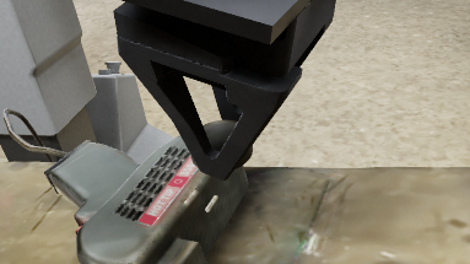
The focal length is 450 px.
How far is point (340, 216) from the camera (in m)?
0.305
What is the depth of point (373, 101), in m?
2.138
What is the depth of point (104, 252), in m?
0.226
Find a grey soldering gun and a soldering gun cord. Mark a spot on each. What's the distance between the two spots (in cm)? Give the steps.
Grey soldering gun: pixel (178, 204), depth: about 24.9 cm
Soldering gun cord: pixel (49, 152), depth: about 36.9 cm
Gap in the image plane: about 13.2 cm
Depth gap = 36.9 - 24.9 = 12.0 cm
Distance = sqrt(gap in the image plane^2 + depth gap^2) = sqrt(13.2^2 + 12.0^2) = 17.8 cm
